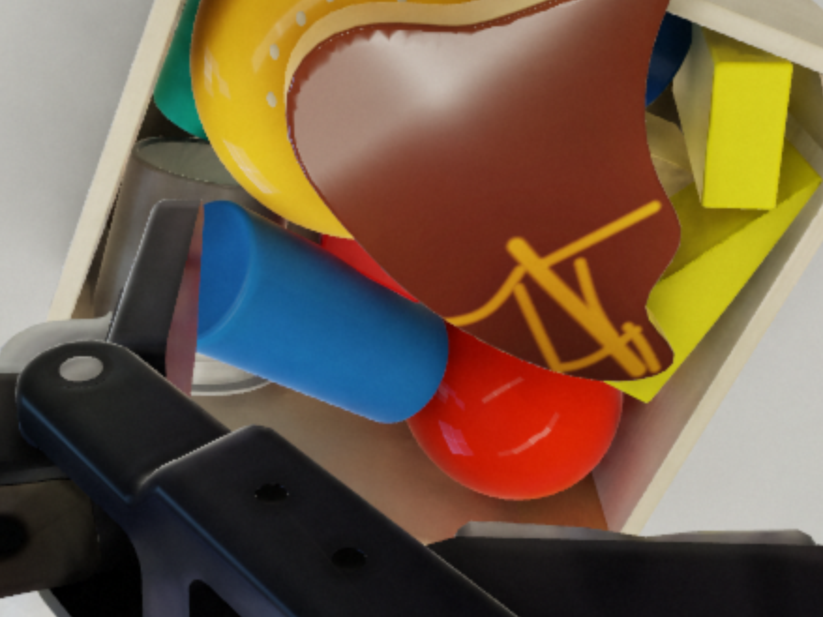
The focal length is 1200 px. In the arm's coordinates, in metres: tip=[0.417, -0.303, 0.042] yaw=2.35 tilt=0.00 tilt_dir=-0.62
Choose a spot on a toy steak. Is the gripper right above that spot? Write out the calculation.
Toy steak: at (445, 186)
Spot straight below the gripper: (482, 133)
Error right in the image ≈ -0.006 m
Error up in the image ≈ -0.010 m
Image right, in the arm's axes = (cos(yaw), sin(yaw)) = (cos(2.35), sin(2.35)) = (-0.703, 0.711)
Image up, in the arm's axes = (-sin(yaw), cos(yaw)) = (-0.711, -0.703)
Move = error right * image right + error up * image up = -0.006 * (-0.703, 0.711) + (-0.010) * (-0.711, -0.703) = (0.011, 0.003) m
New position = tip + move = (0.417, -0.303) + (0.011, 0.003) = (0.428, -0.300) m
Length of the move = sqrt(0.011^2 + 0.003^2) = 0.011 m
Lined up (within 0.02 m)? 0.011 < 0.02, so yes
